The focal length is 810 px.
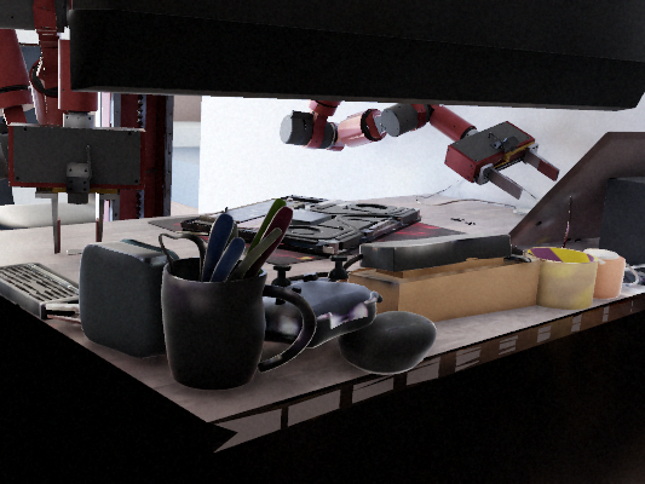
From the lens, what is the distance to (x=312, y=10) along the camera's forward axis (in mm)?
757

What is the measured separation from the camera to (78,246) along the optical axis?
3.492 ft

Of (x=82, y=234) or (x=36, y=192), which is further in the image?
(x=82, y=234)

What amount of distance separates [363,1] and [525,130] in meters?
0.867

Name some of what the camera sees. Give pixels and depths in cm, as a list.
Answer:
- black mug (200, 336): 60.2 cm
- blue utensil (231, 259): 58.6 cm

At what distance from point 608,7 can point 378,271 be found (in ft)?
1.516

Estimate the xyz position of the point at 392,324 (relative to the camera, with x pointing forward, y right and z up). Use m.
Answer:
(0.695, 0.061, -0.071)

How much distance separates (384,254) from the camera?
83.0cm

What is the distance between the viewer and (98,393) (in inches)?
27.55

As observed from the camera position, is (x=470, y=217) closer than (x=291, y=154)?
Yes

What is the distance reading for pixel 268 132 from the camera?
84.35 inches

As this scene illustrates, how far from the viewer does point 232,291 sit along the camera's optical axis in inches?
23.60

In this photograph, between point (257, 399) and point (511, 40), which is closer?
point (257, 399)

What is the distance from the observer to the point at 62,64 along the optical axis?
3.158 ft

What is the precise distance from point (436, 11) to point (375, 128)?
84.2cm

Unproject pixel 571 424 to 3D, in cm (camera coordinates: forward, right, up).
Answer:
(102.9, 31.8, -23.3)

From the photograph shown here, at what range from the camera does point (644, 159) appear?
3.754ft

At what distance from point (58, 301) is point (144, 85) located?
23.0 cm
